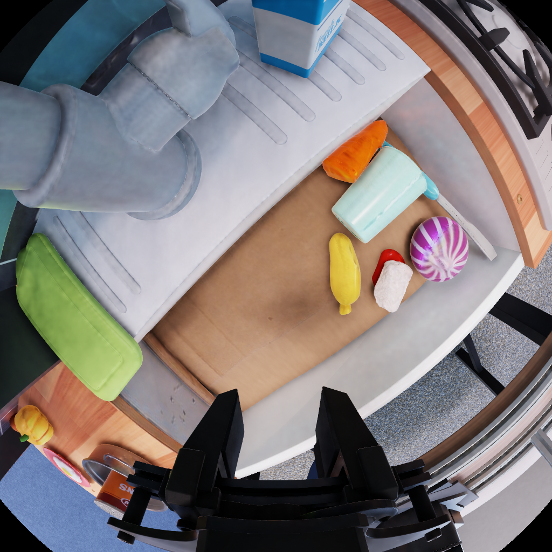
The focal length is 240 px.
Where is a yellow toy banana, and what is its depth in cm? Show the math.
Pixel: (342, 268)
Edge pixels: (329, 274), (360, 273)
Size in pixels = sqrt((360 - 329)^2 + (274 - 273)^2) = 31 px
Physical size ≈ 2.5 cm
Depth = focal length * physical size / size in pixels = 240 * 2.5 / 31 = 19.4 cm
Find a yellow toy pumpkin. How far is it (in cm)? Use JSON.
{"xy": [40, 419], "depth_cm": 15.5}
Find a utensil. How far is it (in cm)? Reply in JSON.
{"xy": [463, 223], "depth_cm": 15.3}
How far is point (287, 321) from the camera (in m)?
0.227
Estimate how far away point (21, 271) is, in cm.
11.0
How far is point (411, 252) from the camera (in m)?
0.178
